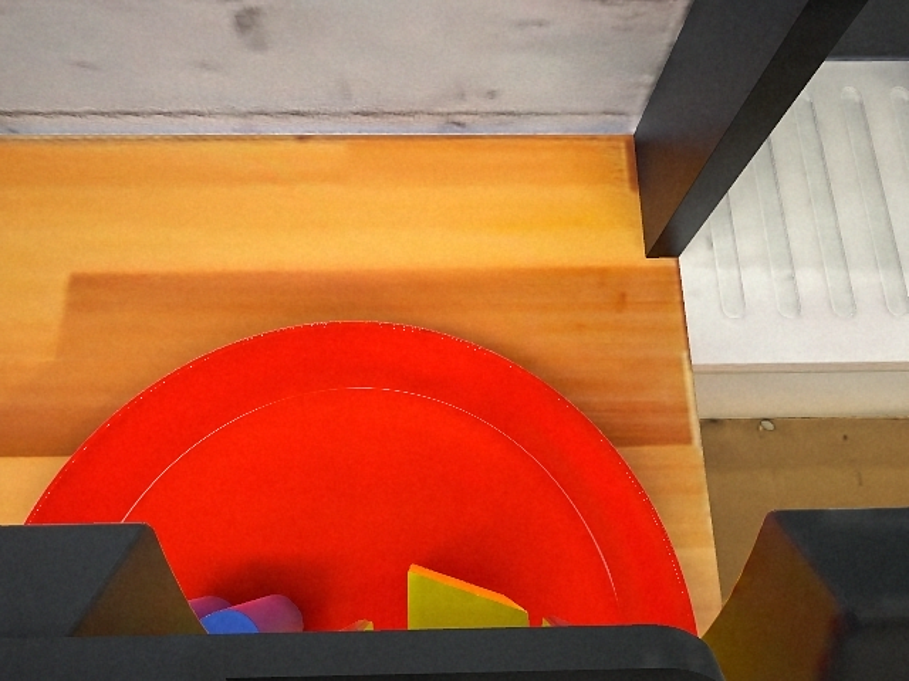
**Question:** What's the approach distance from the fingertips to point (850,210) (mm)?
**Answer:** Looks like 114 mm.

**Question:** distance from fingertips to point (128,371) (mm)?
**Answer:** approx 130 mm

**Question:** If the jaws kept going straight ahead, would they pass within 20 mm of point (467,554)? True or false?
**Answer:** true

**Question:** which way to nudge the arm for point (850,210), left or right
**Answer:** Right, judging by the image.

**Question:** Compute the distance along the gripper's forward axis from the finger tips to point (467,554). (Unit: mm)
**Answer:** 35 mm ahead.

